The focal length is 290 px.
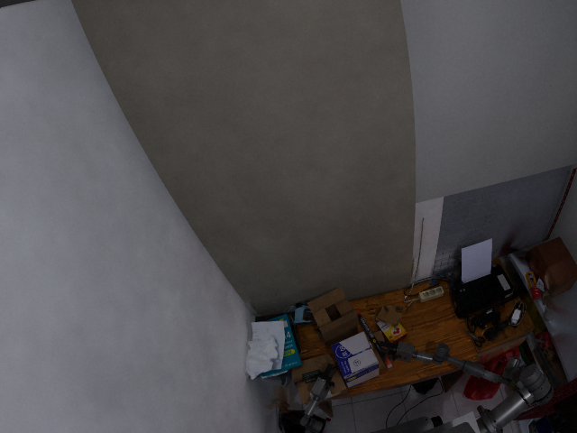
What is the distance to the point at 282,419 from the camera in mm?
1697

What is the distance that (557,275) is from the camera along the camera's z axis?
3.610ft

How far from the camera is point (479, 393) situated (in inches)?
55.57

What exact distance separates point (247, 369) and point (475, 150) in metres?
1.614

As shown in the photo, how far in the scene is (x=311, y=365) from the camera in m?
1.389

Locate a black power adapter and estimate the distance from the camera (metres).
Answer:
(490, 312), 1.326 metres

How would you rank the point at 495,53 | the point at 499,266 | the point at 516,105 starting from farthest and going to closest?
the point at 499,266 → the point at 516,105 → the point at 495,53

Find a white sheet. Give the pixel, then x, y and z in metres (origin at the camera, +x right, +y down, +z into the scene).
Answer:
(257, 327), at (-0.189, 0.677, 1.652)

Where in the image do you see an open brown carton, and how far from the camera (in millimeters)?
[339, 319], 1362 millimeters

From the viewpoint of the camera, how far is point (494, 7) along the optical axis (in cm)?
65.0

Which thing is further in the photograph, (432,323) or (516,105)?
(432,323)

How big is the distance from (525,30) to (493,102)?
35.4 centimetres

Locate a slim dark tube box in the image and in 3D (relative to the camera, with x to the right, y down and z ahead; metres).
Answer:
(370, 335), at (0.448, 0.643, 1.427)

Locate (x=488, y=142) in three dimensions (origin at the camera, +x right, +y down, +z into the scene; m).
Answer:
(0.883, -0.325, 1.030)

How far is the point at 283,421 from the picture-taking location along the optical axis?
169.1cm

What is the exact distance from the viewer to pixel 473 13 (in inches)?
26.80

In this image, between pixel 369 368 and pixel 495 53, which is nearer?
pixel 495 53

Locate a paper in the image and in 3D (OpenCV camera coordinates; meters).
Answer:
(475, 260), at (1.097, 0.256, 1.427)

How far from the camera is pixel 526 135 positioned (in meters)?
0.990

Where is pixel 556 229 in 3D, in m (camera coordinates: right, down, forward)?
(1.918, 0.094, 1.421)

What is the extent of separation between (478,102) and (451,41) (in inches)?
11.27

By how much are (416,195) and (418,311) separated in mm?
773
